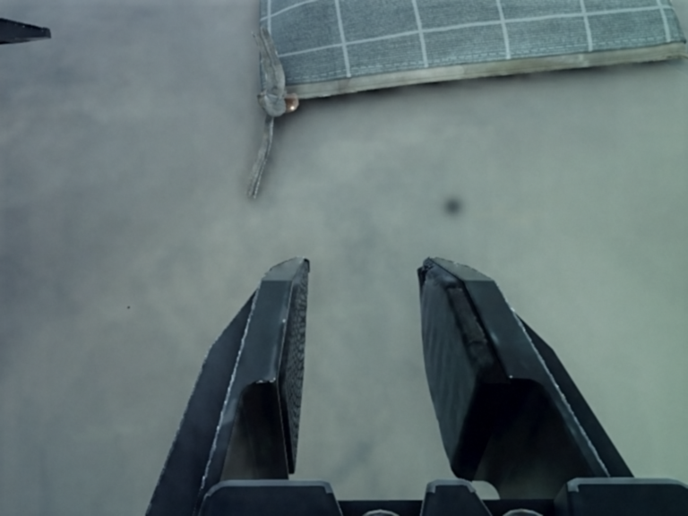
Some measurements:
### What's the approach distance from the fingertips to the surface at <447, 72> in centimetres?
Approx. 12.1 cm.

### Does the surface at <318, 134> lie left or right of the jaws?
Left.

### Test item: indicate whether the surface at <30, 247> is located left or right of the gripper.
Left.

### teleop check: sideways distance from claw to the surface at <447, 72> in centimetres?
Right 4.7 cm.

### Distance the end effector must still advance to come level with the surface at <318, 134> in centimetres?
Approx. 10.5 cm.

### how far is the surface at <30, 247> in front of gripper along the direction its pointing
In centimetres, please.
Approx. 6.0 cm.

